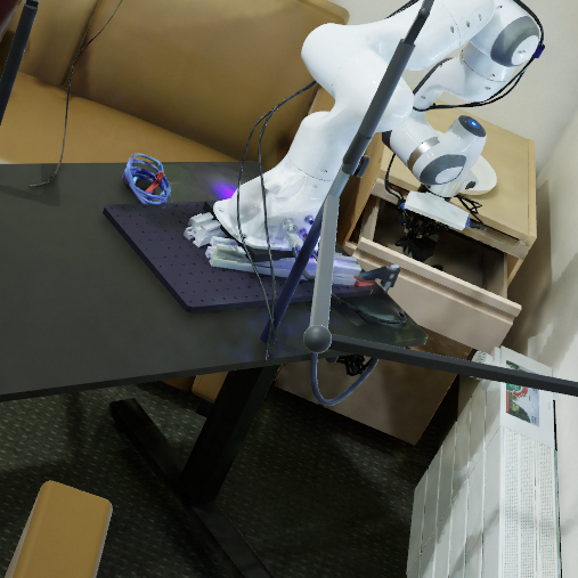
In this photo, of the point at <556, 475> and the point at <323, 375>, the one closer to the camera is the point at <556, 475>.
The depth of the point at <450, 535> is 2.95 m.
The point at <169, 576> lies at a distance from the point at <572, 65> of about 1.77 m.
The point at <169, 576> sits 3.10 m from the camera.
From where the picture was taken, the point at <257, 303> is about 2.67 m away.
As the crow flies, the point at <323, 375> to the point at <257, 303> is 0.99 m.
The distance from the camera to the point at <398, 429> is 3.68 m.
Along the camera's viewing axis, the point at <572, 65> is 3.95 m out.
